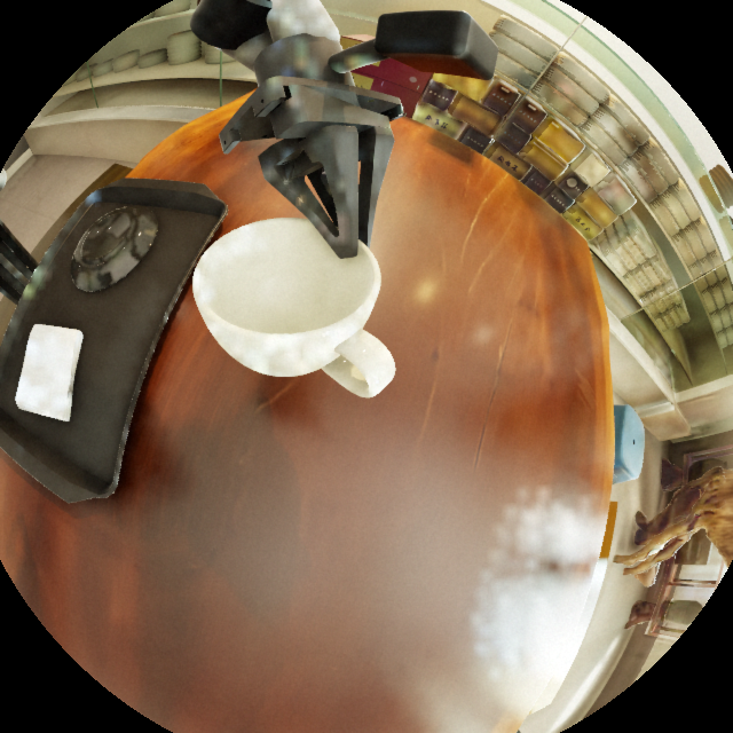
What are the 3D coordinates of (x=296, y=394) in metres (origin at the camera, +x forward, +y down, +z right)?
(0.289, 0.029, -0.073)

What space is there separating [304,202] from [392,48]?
0.338ft

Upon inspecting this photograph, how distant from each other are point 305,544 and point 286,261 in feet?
0.856

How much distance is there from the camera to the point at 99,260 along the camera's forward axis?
232 mm

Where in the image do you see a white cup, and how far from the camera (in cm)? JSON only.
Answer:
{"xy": [282, 278], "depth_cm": 19.2}

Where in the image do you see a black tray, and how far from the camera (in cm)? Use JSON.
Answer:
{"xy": [55, 455], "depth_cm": 17.4}

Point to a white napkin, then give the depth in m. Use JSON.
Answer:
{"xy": [54, 397], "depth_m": 0.184}

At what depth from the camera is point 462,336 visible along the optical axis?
371mm

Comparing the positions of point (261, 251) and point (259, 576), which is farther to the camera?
point (259, 576)

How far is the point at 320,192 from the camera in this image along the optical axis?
0.165 metres

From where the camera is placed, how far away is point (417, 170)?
468 millimetres

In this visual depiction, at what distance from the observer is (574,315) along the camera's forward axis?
19.32 inches

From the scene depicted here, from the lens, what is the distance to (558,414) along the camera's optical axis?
15.56 inches

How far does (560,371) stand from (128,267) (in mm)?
677

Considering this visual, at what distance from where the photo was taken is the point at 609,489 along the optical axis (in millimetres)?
402

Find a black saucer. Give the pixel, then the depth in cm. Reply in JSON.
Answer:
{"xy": [120, 243], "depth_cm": 24.5}

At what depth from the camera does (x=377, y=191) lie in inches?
5.74

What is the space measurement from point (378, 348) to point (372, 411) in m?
0.178

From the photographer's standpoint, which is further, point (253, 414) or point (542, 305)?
point (542, 305)

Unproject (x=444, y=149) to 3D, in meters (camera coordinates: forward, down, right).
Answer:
(0.537, -0.528, 0.191)

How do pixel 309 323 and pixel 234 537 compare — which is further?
pixel 234 537
